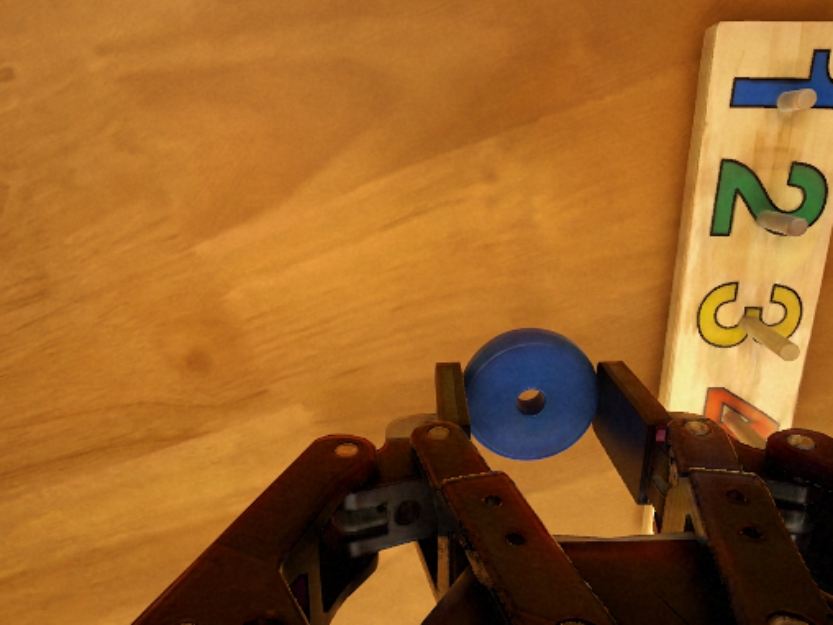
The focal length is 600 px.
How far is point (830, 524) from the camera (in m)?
0.121
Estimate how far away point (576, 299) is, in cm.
24.4
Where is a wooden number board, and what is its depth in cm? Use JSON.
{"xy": [722, 292], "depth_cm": 23.2}
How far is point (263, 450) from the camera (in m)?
0.263
